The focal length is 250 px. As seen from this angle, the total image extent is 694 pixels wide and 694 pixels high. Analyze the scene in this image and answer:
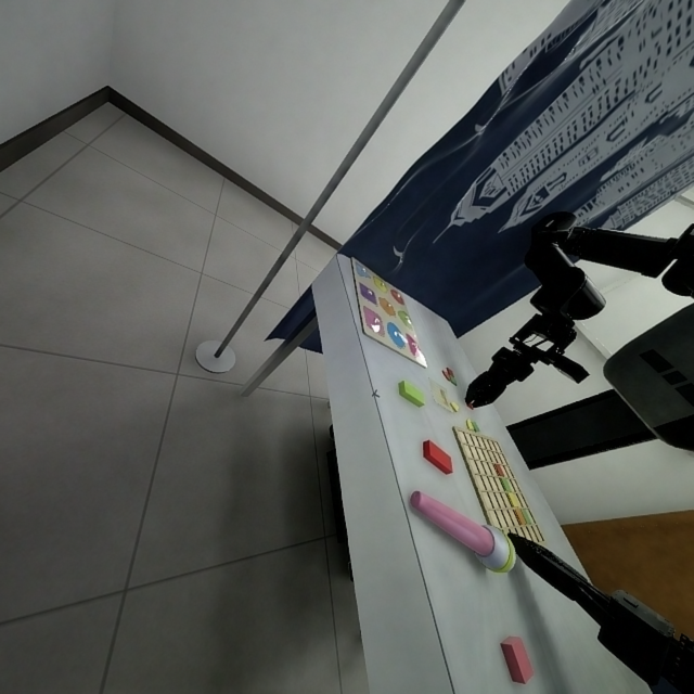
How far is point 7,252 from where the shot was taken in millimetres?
794

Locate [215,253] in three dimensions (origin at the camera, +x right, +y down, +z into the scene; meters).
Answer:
(-0.758, -0.540, 1.413)

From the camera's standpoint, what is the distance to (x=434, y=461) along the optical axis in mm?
405

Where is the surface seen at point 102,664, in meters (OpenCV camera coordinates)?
(-0.520, 0.674, 0.522)

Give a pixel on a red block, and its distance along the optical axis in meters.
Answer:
(445, 461), 0.415 meters

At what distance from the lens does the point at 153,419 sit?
0.81m

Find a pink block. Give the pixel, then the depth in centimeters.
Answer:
(515,659), 28.7 centimeters

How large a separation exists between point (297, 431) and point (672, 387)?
44.75 inches

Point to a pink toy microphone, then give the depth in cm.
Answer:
(498,556), 32.8 cm

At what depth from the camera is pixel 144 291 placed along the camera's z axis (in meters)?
1.02

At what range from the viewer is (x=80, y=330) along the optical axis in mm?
809

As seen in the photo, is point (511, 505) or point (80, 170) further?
point (80, 170)

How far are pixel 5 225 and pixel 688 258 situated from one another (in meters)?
1.96

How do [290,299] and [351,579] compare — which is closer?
[351,579]

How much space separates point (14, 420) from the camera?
62.1cm

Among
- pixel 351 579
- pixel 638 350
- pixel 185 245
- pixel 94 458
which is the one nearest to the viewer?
pixel 638 350

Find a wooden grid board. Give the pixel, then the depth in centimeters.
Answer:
(490, 497), 46.9 centimeters

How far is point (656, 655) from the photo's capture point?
27.0cm

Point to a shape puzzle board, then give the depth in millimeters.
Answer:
(380,304), 609 millimeters

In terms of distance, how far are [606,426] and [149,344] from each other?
153.2 centimetres

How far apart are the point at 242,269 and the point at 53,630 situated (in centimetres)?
144.2

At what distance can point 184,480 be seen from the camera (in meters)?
0.77
